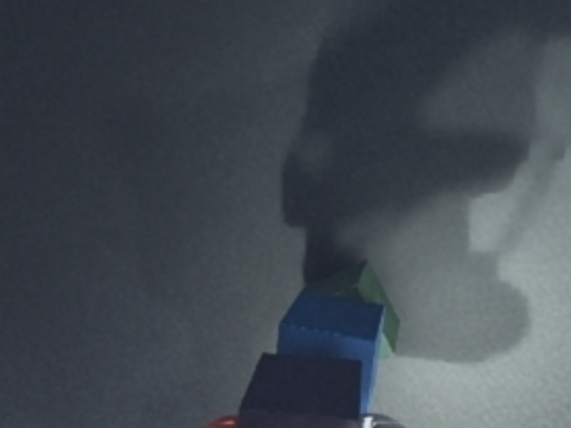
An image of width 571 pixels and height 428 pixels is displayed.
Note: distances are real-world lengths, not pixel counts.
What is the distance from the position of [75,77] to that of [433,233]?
0.515 feet

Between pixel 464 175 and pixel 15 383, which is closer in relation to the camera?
pixel 464 175

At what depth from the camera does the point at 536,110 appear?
7.96 inches

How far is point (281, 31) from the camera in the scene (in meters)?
0.22

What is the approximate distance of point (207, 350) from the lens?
0.26 meters

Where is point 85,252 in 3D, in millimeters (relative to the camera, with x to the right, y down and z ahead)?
(-88, 17, 261)

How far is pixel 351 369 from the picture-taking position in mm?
158

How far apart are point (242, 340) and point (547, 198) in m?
0.13

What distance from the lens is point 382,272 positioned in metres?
0.23

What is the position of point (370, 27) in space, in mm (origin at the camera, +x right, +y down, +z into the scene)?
(30, -66, 210)

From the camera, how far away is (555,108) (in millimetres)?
201

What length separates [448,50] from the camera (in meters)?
0.20

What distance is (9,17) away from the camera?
0.24m

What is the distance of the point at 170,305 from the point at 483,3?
0.559 feet

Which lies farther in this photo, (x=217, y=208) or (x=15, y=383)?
(x=15, y=383)

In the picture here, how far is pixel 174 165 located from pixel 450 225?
0.364 ft

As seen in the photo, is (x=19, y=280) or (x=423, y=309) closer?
(x=423, y=309)
